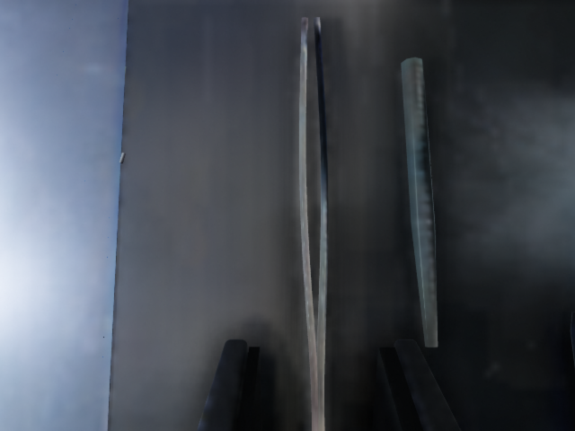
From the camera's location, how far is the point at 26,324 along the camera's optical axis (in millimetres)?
103

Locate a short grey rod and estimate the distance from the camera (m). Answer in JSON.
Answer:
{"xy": [428, 239], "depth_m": 0.101}

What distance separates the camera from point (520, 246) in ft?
0.345

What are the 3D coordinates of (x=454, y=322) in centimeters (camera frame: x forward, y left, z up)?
(10.2, -3.8, -2.4)

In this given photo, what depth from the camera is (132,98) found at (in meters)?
0.114

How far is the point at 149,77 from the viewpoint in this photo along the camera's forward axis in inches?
4.53

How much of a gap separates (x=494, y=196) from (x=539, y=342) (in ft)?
0.113

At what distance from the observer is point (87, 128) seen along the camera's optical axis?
11.2 centimetres

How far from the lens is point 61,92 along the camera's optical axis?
0.114m

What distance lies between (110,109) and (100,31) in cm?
2.2

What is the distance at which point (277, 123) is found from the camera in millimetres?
112

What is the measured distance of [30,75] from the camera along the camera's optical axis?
11.5 centimetres

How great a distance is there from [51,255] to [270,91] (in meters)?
0.065

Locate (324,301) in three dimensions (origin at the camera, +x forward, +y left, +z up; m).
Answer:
(0.098, -0.008, -0.018)

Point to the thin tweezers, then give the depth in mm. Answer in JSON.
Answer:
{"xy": [319, 411], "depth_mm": 93}

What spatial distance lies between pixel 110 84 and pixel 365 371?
9.2 centimetres
